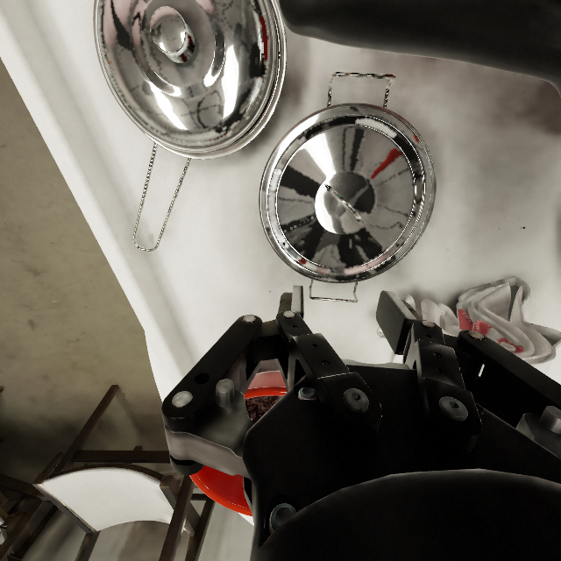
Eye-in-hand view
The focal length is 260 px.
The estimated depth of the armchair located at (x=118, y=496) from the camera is 96.1 cm.
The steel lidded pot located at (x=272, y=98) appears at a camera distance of 14.2 cm.
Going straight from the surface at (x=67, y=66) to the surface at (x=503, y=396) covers 28.7 cm.
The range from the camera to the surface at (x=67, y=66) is 16.2 cm.
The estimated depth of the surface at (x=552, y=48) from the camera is 9.0 cm.
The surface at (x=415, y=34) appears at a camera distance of 8.9 cm.
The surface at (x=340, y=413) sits 6.6 cm from the camera.
